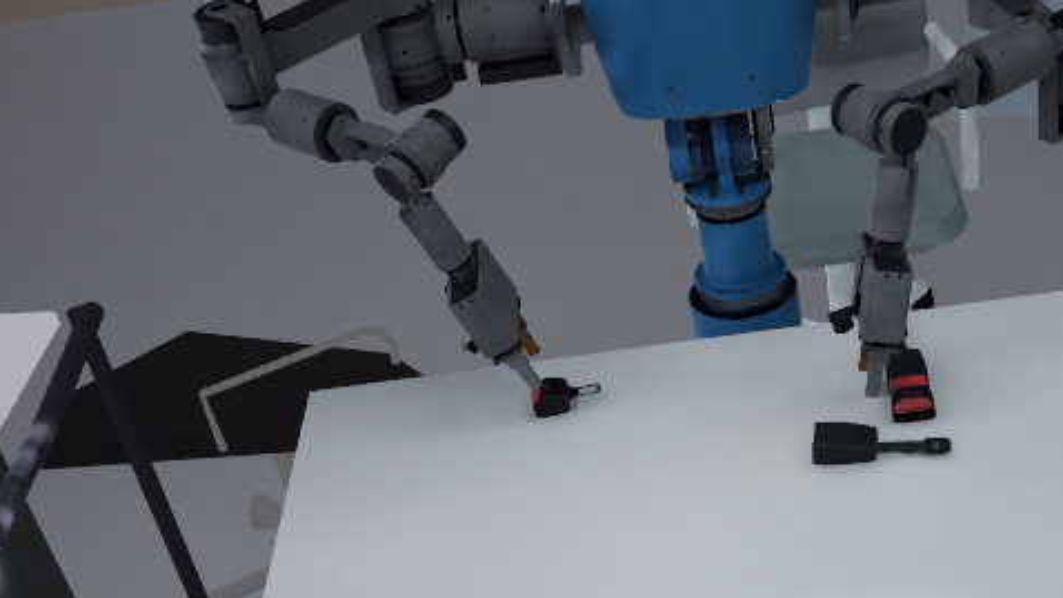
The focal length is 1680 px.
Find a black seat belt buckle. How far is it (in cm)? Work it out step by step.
Position in the image: (826, 447)
Edge pixels: (811, 443), (951, 443)
Size in pixels = 951 - 811 = 140 px
Actual size ≈ 16.3 cm
Depth = focal length × actual size / size in pixels = 1680 × 16.3 / 140 = 195.6 cm
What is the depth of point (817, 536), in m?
1.861
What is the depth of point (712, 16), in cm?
211.5
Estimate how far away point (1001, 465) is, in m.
1.914
